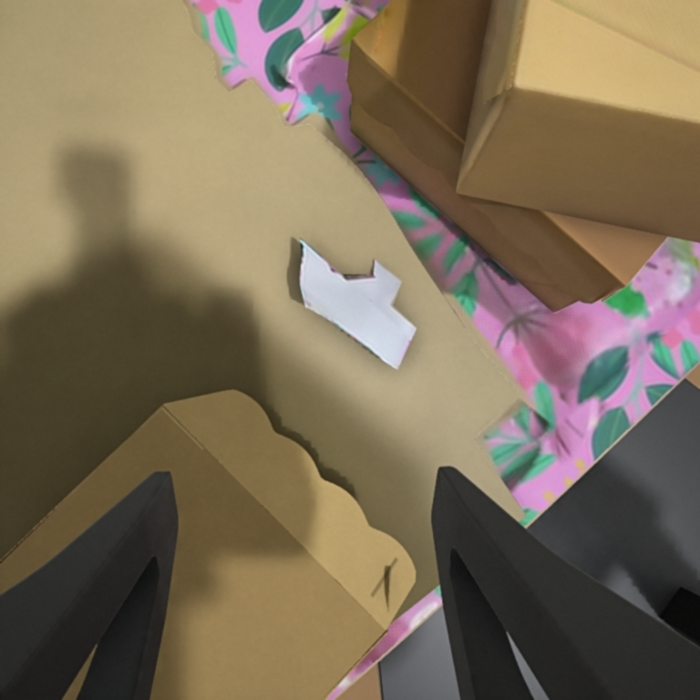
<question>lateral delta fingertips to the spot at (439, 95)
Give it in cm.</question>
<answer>right by 5.3</answer>
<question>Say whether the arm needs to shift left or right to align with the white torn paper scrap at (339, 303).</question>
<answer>right</answer>
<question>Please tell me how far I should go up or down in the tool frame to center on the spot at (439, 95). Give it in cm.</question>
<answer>up by 5.2</answer>
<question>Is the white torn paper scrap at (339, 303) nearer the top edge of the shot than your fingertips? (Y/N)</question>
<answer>Y.</answer>
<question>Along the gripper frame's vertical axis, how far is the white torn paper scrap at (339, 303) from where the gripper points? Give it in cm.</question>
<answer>down by 3.6</answer>
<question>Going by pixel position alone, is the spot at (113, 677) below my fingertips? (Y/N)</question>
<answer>Y.</answer>
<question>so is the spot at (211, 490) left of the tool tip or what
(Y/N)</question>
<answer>Y.</answer>
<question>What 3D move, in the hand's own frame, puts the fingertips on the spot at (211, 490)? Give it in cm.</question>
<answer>left by 3.6, down by 6.6 and forward by 7.0</answer>
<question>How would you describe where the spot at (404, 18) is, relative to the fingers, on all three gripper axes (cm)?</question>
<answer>right by 4.1, up by 7.7 and forward by 17.8</answer>
